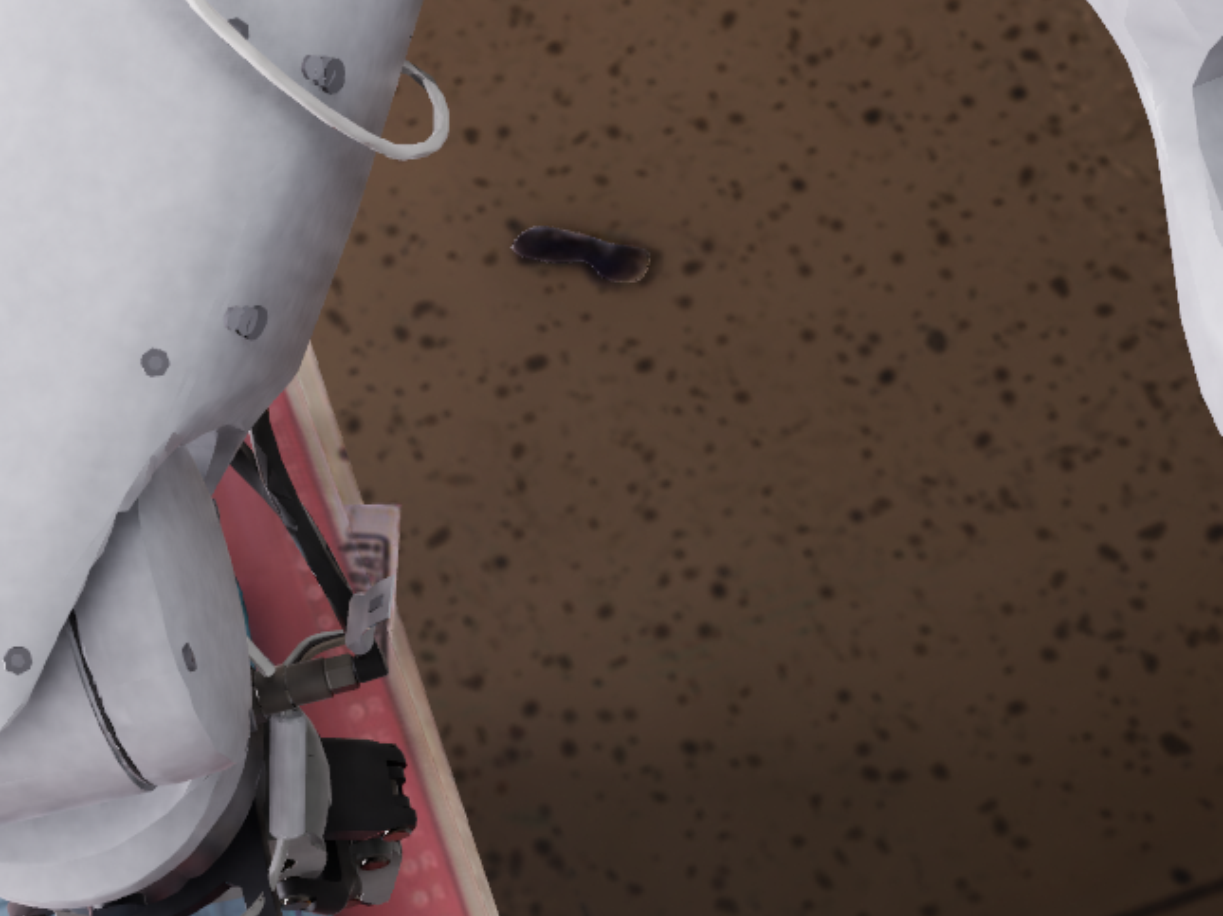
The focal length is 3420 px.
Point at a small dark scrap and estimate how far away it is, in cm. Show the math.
Position in the image: (603, 256)
Edges: (518, 238), (646, 269)
Size in the image = sqrt((646 - 518)^2 + (269 - 238)^2) = 132 px
Physical size: about 7.5 cm
Distance = focal length * physical size / size in the image = 3420 * 7.5 / 132 = 194.3 cm
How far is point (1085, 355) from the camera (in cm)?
192.6
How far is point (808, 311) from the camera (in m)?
1.935
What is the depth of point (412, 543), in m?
1.875
